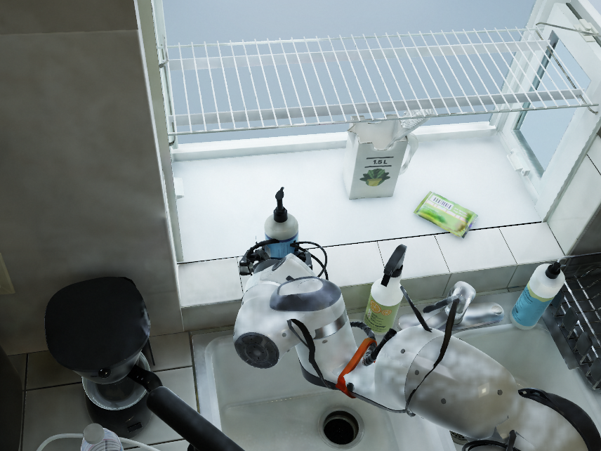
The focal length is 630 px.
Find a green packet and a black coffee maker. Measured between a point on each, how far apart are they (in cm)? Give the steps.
Green packet: at (434, 213), depth ≈ 145.6 cm
Black coffee maker: at (100, 330), depth ≈ 102.1 cm
Offset in the image plane ≈ 65.8 cm
Depth offset = 145.6 - 102.1 = 43.5 cm
Total distance = √(offset in the image plane² + depth offset²) = √(65.8² + 43.5²) = 78.9 cm
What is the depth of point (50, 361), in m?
1.253
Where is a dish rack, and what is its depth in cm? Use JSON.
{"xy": [588, 263], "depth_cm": 143.9}
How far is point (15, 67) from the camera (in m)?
0.775
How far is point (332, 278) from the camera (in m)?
1.338
